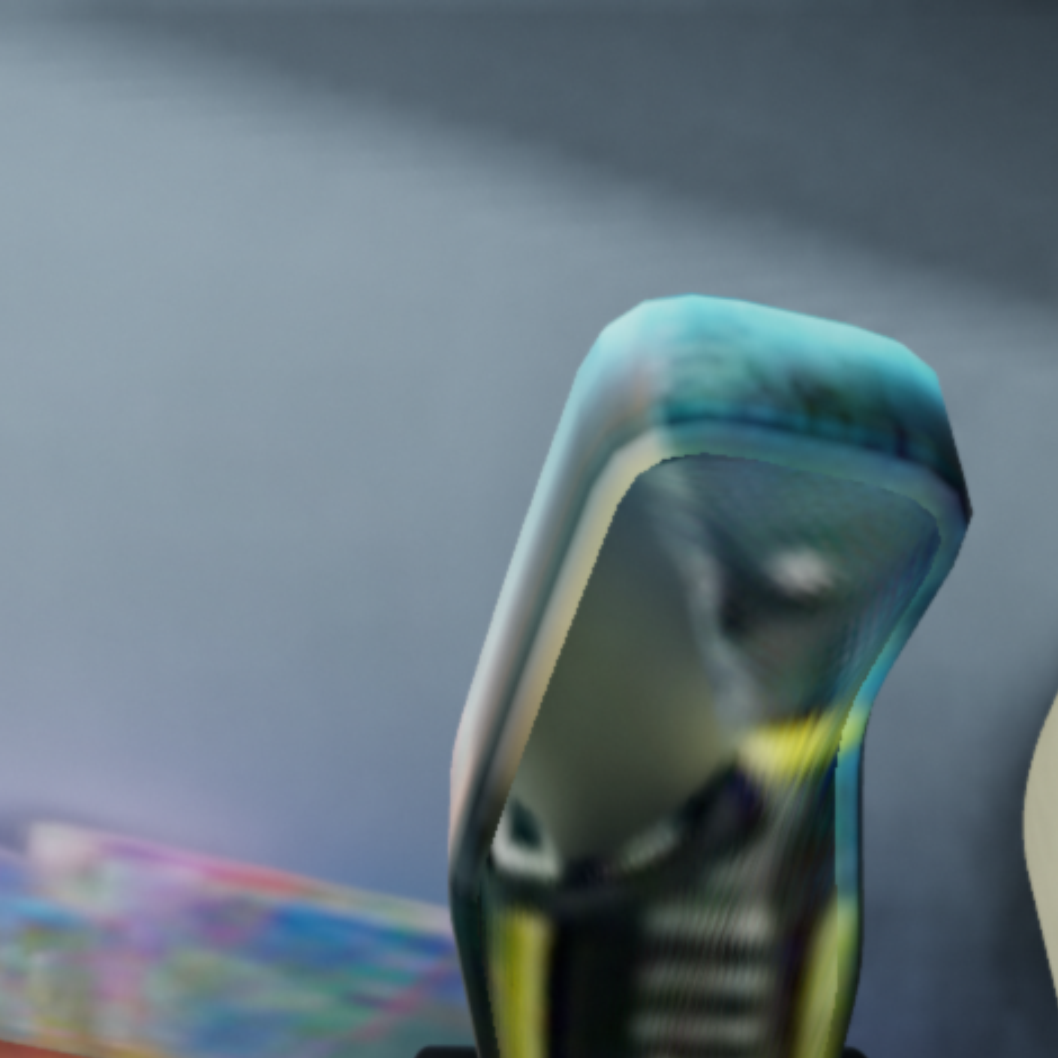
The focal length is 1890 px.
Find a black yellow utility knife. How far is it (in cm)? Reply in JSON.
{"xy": [613, 746], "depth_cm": 8.2}
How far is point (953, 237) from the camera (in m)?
0.144
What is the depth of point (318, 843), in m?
0.194
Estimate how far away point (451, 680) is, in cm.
17.8
